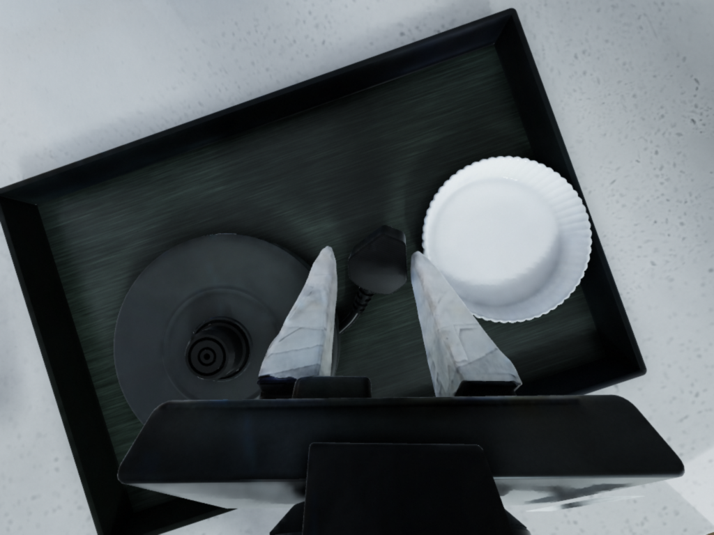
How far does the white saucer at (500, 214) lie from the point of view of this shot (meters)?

0.152m from the camera.

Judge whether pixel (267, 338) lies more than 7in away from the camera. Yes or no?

No.

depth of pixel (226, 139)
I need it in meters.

Depth: 0.159m.

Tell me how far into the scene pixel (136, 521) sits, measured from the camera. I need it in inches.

Roughly 5.9in.

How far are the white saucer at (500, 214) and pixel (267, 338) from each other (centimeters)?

Just about 17.0cm.

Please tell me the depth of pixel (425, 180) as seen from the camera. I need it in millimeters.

Close to 156mm.

